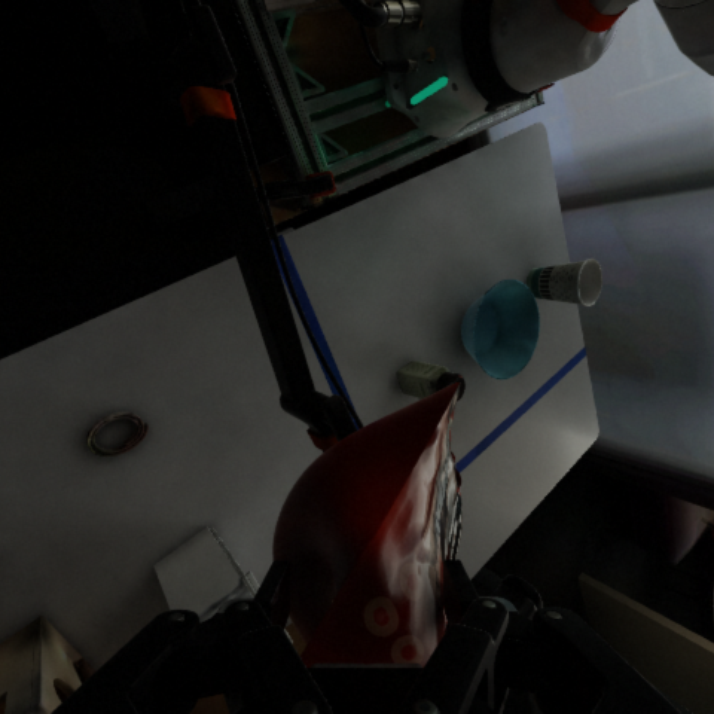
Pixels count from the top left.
[request] Camera view: the rolled brown strap seen at (x=137, y=439) left or right of the gripper? Return JSON.
[reply] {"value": "left"}
[request] Up or down in my own frame, to aim at the rolled brown strap seen at (x=137, y=439)? Return JSON.
[reply] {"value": "up"}
[request] How much does the wrist need to advance for the fingertips to be even with the rolled brown strap seen at (x=137, y=439) in centimetres? Return JSON.
[reply] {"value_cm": 30.5}
